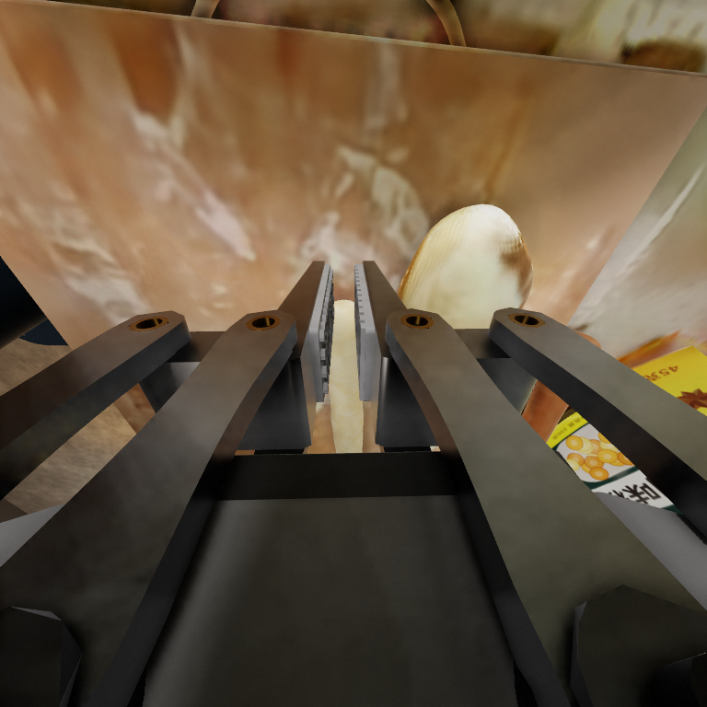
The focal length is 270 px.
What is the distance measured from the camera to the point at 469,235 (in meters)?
0.11

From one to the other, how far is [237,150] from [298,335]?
108mm

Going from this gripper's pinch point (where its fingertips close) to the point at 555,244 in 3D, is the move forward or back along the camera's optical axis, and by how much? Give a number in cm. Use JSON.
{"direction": "forward", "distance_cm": 4.5}

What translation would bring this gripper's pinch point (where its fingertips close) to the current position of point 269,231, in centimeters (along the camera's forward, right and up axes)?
(2.6, -3.8, 3.6)

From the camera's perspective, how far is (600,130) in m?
0.12

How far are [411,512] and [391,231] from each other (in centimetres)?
13.8

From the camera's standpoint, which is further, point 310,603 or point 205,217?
point 205,217

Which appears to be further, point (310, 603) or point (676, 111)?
point (676, 111)

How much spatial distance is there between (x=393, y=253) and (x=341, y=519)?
14.2cm

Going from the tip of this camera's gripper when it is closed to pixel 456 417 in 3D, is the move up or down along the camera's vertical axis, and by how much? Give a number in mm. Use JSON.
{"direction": "down", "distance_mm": 31}

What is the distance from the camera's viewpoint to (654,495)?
0.850 ft

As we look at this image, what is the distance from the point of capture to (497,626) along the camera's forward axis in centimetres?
1.9

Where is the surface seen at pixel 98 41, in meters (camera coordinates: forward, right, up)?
(0.091, -0.087, 0.106)

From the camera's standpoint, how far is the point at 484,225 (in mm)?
108

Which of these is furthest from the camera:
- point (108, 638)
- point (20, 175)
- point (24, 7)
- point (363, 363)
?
point (20, 175)

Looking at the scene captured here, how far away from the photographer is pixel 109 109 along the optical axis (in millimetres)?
101

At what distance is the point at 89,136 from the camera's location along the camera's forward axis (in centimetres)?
10.5

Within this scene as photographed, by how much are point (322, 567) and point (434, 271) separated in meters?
0.12

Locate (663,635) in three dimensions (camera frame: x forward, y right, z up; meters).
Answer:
(0.014, 0.017, -0.015)

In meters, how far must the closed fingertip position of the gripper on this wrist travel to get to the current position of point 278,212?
0.06

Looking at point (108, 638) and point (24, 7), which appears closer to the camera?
point (108, 638)

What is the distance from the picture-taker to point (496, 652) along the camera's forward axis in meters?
0.02

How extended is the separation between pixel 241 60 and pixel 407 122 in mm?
66

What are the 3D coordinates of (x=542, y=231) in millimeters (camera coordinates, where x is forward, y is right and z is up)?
(146, 104, 67)

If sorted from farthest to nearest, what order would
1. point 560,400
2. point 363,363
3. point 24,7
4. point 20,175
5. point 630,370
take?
point 560,400, point 20,175, point 24,7, point 363,363, point 630,370

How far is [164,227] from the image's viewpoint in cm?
12.7

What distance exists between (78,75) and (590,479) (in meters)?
0.46
